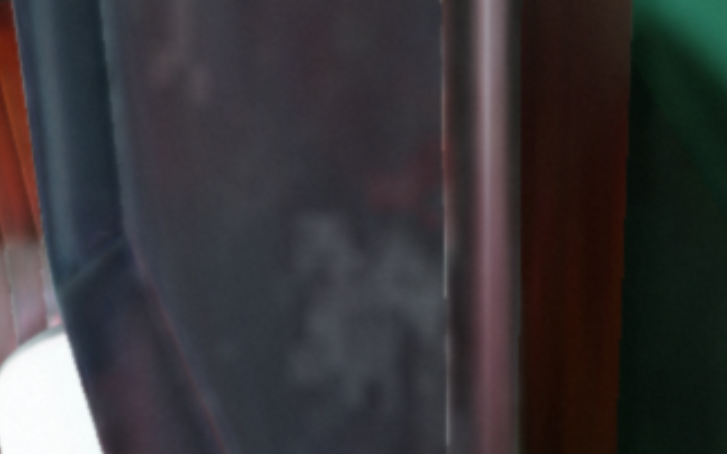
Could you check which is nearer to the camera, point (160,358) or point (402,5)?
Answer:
point (402,5)
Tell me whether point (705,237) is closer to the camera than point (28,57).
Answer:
yes
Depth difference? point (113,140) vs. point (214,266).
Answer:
roughly 4.4 inches
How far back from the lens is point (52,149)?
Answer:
roughly 15.2 inches
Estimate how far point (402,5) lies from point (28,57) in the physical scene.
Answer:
roughly 10.2 inches
